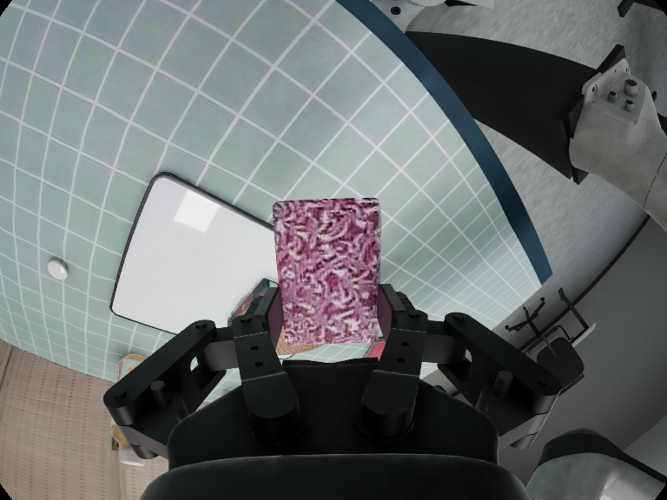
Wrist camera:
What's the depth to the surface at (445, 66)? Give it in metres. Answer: About 0.483 meters
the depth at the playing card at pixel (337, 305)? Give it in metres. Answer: About 0.156 meters
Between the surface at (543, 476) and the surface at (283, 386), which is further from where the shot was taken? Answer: The surface at (543, 476)
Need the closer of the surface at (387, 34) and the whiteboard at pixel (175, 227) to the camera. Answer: The surface at (387, 34)
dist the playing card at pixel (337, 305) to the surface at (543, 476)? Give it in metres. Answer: About 0.294 meters
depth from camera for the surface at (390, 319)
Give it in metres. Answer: About 0.120 meters
